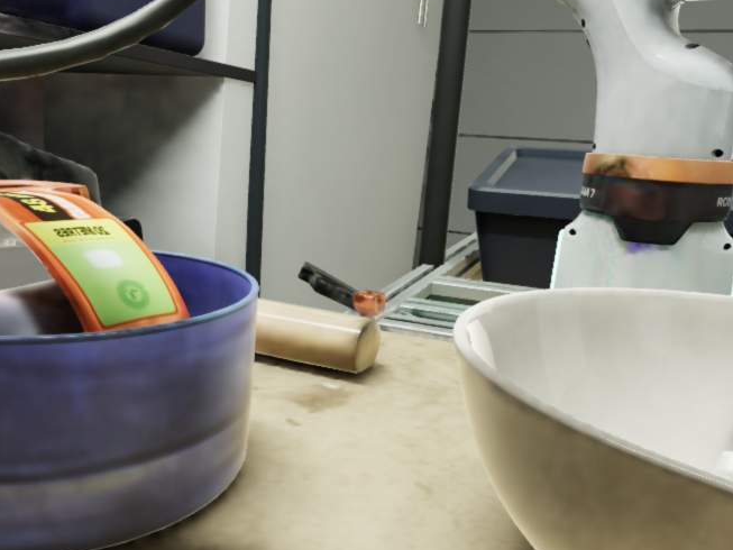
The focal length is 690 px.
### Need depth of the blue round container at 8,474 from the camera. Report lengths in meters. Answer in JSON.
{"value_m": 0.127}

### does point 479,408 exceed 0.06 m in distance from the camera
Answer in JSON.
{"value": true}

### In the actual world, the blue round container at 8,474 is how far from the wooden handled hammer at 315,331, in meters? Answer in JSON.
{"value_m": 0.144}

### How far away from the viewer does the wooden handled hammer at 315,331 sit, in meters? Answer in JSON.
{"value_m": 0.261}

